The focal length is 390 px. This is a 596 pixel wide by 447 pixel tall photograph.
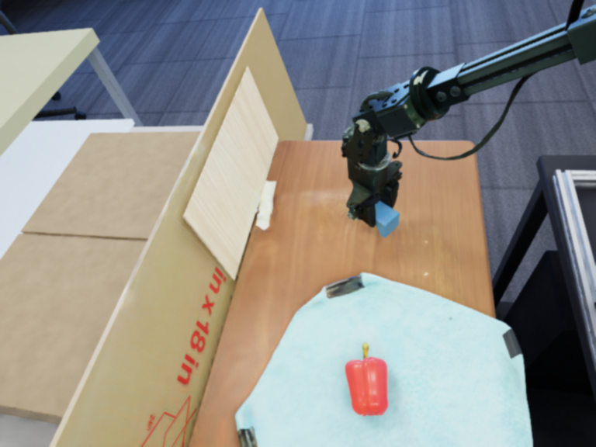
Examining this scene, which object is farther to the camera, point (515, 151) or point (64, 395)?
point (515, 151)

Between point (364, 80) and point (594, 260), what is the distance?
167.5cm

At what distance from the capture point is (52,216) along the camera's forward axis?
689 mm

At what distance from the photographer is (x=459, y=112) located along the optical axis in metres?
1.735

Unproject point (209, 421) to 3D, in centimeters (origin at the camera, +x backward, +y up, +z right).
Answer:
(-46.5, -23.4, -10.4)

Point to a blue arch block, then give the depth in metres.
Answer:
(385,221), 0.531 metres

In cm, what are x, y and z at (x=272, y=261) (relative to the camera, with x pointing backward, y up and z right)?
(-58.7, -5.6, -3.8)

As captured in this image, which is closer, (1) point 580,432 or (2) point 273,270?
(2) point 273,270

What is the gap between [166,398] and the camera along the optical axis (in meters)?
0.432

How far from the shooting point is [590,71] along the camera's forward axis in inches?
69.34

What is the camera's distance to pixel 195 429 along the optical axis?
46.2 cm

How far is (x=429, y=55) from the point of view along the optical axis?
2033mm

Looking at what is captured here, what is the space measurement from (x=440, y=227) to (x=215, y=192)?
32.6 cm

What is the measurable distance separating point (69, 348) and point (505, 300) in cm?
115.7

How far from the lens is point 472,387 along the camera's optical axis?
1.439ft

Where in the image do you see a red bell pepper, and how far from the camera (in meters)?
(372, 370), 0.421 meters

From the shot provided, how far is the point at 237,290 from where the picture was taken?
1.856ft

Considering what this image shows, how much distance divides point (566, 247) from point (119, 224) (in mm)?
679

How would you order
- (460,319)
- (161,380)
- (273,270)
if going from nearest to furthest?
(161,380) → (460,319) → (273,270)
